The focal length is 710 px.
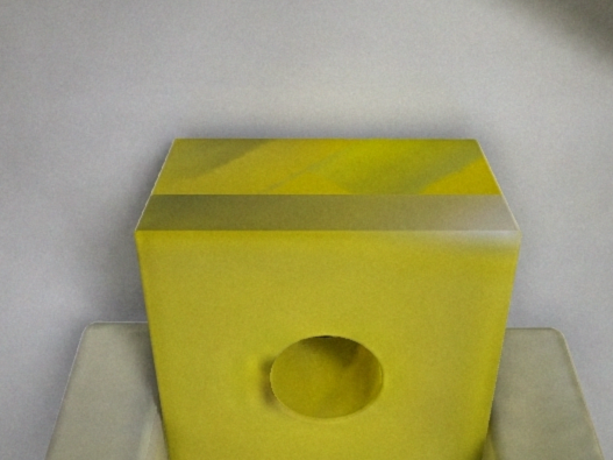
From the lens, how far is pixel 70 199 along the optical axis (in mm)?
125

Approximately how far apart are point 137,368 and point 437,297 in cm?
5.1

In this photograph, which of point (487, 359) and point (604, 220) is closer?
point (487, 359)

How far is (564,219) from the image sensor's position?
0.415 feet

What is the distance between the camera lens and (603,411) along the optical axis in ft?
0.494

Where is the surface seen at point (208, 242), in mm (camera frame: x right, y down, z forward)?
(-13, 2, 91)

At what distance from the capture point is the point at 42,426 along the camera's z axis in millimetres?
154

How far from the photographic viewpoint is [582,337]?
0.140 meters

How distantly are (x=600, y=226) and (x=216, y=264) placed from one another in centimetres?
7.3

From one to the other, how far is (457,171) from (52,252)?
75mm

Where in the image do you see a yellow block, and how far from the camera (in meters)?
[242, 311], 0.097 meters

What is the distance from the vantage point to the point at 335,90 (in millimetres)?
115

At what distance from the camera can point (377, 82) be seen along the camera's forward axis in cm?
11.4

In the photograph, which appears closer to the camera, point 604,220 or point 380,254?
point 380,254

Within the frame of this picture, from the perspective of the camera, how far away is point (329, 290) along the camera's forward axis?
0.310ft

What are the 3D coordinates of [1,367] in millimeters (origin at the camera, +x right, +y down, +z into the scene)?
(-62, 28, 145)

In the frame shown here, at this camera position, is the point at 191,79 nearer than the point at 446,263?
No

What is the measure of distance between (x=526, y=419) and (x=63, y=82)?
0.090m
